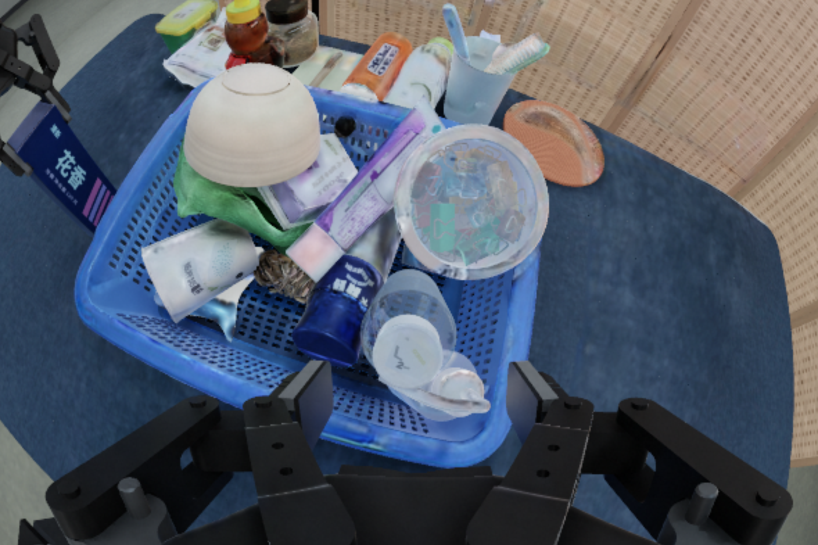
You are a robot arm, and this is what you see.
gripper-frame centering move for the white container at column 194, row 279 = Left by 18 centimetres, up by 2 centimetres.
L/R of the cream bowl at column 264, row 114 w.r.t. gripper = Left.
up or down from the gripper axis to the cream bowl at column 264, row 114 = Up.
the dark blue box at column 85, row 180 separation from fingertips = 36 centimetres.
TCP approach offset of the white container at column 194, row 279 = 12 centimetres.
